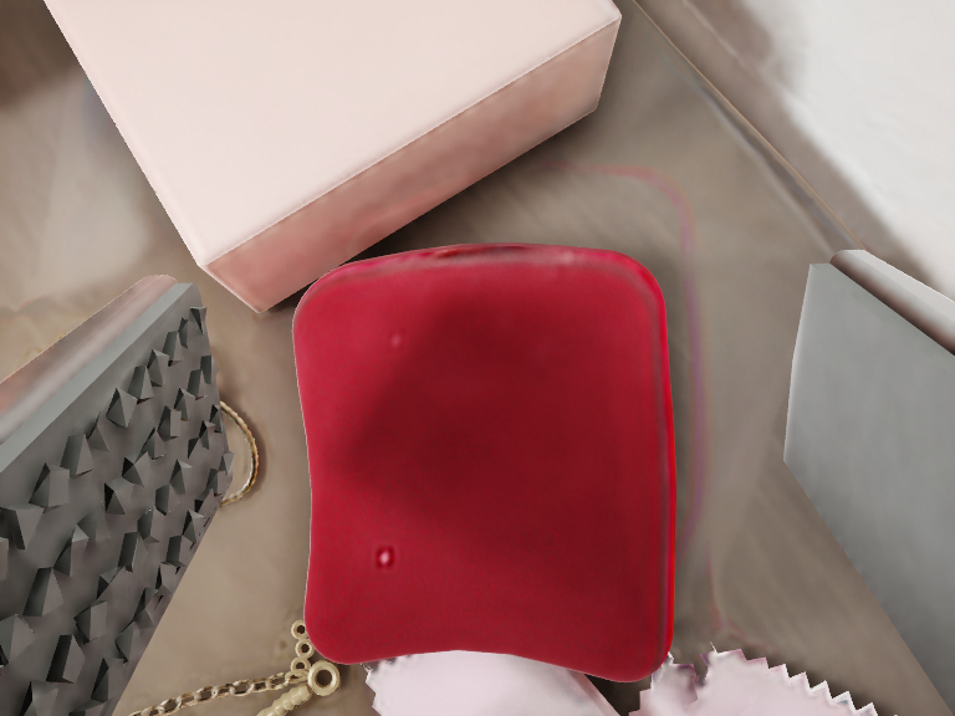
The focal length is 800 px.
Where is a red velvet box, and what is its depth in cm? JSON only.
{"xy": [540, 510], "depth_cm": 10.6}
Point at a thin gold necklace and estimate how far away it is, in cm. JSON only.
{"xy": [233, 417], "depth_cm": 14.0}
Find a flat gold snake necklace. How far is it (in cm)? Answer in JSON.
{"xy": [304, 688], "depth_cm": 13.1}
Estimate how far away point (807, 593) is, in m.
0.135
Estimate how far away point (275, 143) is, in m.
0.117
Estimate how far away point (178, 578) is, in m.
0.078
